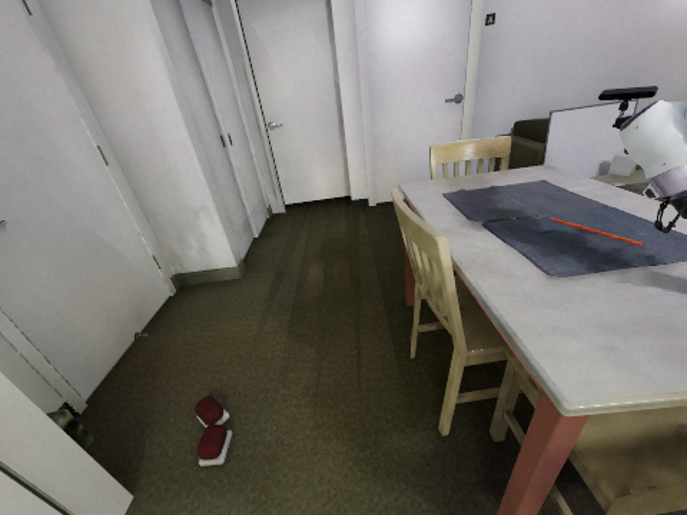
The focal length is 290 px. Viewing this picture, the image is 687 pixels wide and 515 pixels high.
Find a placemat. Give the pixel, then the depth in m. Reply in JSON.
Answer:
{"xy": [490, 202], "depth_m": 1.140}

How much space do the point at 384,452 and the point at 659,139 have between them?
1.19 m

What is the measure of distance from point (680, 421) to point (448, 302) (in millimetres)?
561

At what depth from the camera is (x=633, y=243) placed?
0.79m

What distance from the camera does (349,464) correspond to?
108.0cm

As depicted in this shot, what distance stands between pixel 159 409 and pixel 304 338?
2.537 ft

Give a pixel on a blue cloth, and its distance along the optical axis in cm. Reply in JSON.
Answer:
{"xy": [563, 252], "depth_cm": 79.3}

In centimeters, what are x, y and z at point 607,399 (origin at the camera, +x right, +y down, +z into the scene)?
(39.9, 21.5, 45.0)

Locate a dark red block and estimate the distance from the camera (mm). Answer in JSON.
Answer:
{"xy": [212, 417], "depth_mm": 1215}

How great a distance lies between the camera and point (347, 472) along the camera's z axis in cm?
105.7

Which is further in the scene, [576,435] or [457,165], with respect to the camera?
[457,165]

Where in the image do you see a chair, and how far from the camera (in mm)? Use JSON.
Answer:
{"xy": [475, 326], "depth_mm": 1001}

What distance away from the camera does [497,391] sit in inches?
41.69

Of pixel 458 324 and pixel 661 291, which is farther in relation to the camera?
pixel 458 324

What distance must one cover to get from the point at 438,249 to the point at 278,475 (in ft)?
3.36

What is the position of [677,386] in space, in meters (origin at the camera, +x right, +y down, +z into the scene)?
(0.508, 0.196, 0.456)

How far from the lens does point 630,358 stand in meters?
0.51

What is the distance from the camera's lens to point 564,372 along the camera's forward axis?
0.49 m

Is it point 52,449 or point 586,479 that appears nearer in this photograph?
point 586,479

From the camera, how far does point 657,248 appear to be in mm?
763

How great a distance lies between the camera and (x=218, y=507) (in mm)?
1003
